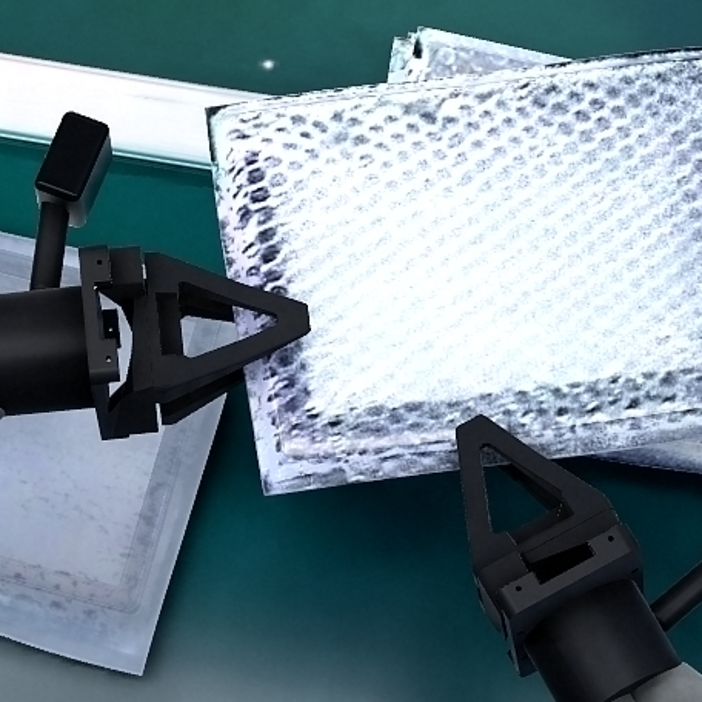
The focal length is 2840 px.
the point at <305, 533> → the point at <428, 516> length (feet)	0.2
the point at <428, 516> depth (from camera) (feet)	4.6
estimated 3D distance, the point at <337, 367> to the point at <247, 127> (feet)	0.4
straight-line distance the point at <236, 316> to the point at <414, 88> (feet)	0.5
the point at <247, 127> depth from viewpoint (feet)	4.4
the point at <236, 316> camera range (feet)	4.3
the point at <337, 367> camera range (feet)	4.3
